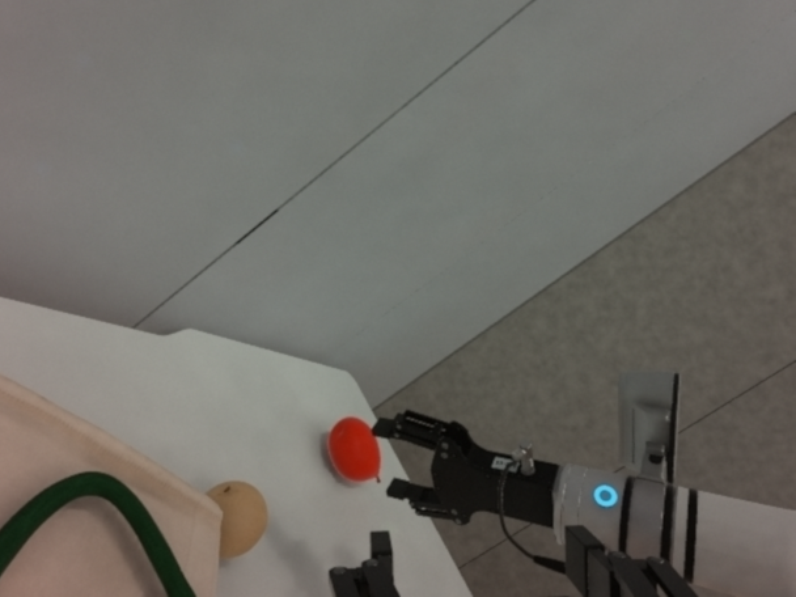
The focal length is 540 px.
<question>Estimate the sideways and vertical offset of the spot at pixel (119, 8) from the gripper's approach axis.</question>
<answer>To center the spot at pixel (119, 8) on the tool axis, the gripper moves 0.185 metres left and 0.268 metres up.</answer>
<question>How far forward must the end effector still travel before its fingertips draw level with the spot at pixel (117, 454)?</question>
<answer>The spot at pixel (117, 454): 0.168 metres.</answer>
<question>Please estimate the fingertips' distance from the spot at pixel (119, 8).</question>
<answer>Roughly 0.354 metres.</answer>
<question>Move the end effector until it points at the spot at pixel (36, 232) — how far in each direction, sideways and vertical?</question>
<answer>Move the gripper 0.292 metres left and 0.145 metres up.</answer>
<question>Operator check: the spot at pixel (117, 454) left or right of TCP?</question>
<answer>Going by the photo, left.</answer>
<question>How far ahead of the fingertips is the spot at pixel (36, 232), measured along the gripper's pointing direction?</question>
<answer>That'd be 0.247 metres.</answer>
